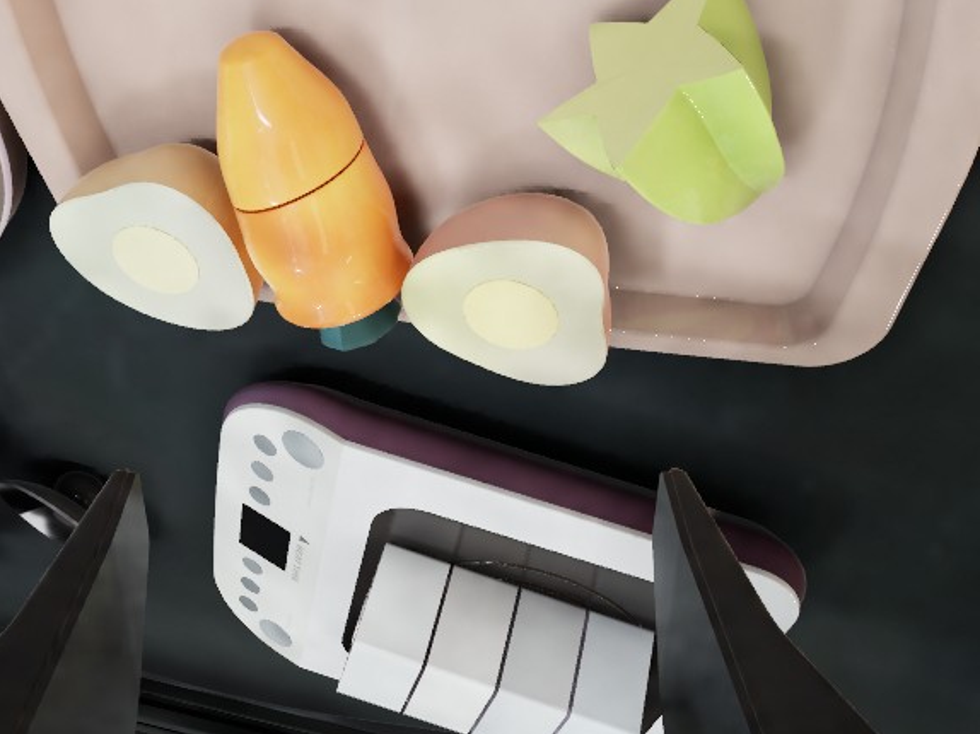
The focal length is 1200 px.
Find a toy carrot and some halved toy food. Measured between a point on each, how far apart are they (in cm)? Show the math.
Toy carrot: pixel (318, 267), depth ≈ 27.6 cm
Halved toy food: pixel (530, 282), depth ≈ 27.3 cm
Difference in the image plane ≈ 4.9 cm
Depth difference = 27.6 - 27.3 = 0.3 cm
Straight-line distance = √(difference in the image plane² + depth difference²) = √(4.9² + 0.3²) = 4.9 cm
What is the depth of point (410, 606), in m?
0.358
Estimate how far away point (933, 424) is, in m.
0.322
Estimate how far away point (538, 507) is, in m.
0.338
